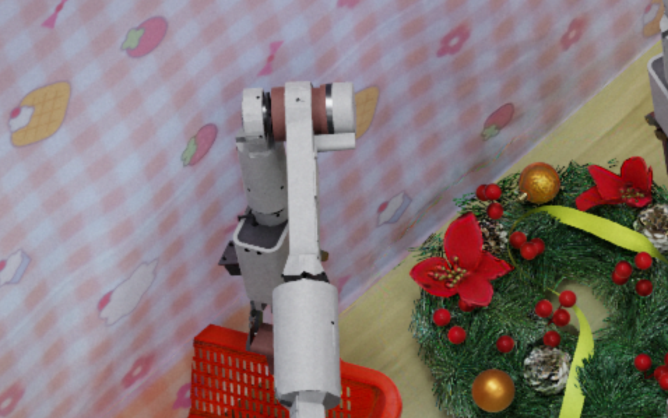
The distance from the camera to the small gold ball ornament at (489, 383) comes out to 3.32 m.
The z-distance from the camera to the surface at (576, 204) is 3.42 m.
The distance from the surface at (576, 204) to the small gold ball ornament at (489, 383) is 0.21 m.
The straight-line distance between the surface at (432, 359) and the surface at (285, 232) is 0.29 m.
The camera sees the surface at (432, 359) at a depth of 3.38 m.
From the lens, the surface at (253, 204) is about 3.13 m away.
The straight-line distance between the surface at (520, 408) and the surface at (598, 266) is 0.18 m.
